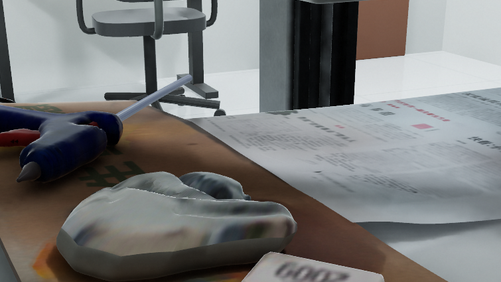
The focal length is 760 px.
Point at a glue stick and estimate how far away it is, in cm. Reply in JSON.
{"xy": [144, 101], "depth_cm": 61.3}
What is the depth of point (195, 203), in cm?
38.0
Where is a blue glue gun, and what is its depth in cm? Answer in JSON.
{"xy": [73, 139], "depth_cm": 47.1}
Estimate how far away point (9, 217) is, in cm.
40.8
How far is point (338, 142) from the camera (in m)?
0.597
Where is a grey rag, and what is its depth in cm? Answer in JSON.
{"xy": [150, 213], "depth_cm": 36.3}
